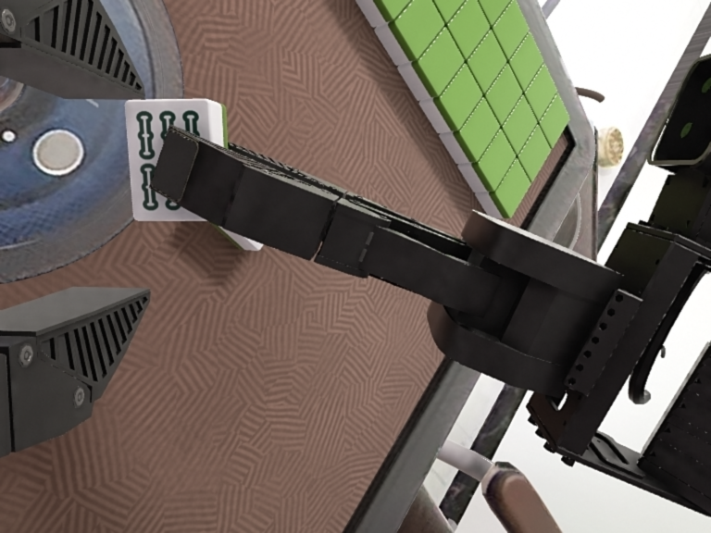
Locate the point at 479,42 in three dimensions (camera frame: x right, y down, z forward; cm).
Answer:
(11.0, -20.0, 51.3)

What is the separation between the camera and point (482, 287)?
21.9 cm

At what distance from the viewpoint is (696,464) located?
23.4 centimetres

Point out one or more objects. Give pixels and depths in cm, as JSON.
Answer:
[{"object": "armchair", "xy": [532, 514], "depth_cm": 78.7}]

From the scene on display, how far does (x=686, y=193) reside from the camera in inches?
8.91

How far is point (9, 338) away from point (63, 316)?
20mm

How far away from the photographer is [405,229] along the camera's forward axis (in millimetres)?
233

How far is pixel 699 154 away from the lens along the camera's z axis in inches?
9.73

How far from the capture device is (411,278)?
219mm

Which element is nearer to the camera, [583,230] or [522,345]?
[522,345]

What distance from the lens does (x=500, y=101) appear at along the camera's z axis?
1.761 feet

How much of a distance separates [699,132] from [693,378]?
0.104m

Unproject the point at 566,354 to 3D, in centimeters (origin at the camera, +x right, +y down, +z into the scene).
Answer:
(8.1, 3.4, 22.2)

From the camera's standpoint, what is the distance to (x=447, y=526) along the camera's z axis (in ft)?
3.234

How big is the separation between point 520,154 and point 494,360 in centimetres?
39.1

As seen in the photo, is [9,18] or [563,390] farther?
[563,390]

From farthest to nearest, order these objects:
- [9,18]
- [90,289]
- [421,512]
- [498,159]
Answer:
[421,512] > [498,159] > [90,289] > [9,18]

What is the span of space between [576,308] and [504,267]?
0.030m
